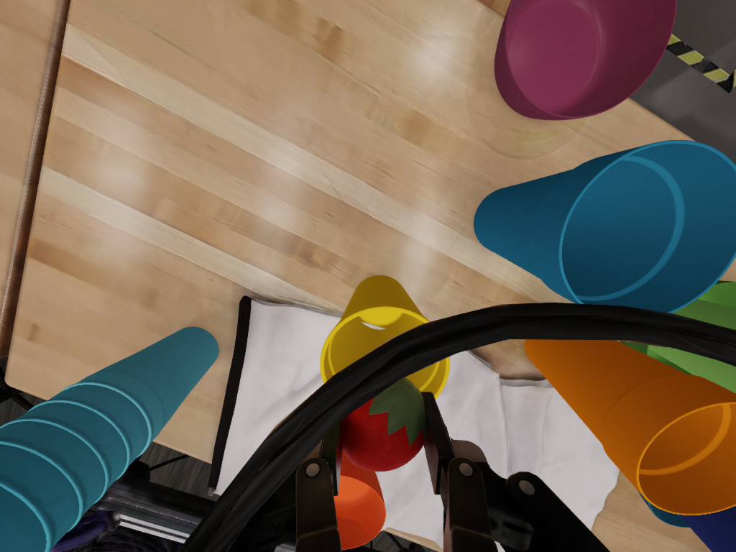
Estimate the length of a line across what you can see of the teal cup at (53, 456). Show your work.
Actual span ≈ 6.5 cm
Endpoints: (27, 421), (91, 506)
Span in the image = √((91 - 27)² + (506 - 421)²) = 106 px
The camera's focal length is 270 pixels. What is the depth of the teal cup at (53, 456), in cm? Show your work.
Distance = focal length × actual span / span in the image = 270 × 6.5 / 106 = 16.6 cm
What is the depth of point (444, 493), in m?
0.101
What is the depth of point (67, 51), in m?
0.245
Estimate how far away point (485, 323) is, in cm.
6.6
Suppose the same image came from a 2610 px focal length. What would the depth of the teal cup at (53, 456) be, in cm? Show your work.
Distance = focal length × actual span / span in the image = 2610 × 6.5 / 106 = 160.0 cm
